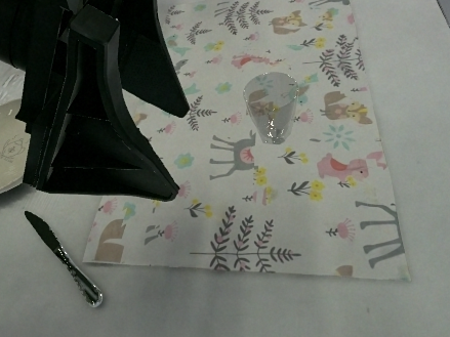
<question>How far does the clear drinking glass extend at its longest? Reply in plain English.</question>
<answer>It's about 88 mm long.</answer>
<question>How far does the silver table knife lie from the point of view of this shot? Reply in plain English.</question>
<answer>Depth: 373 mm.</answer>
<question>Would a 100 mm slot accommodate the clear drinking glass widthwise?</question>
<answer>yes</answer>
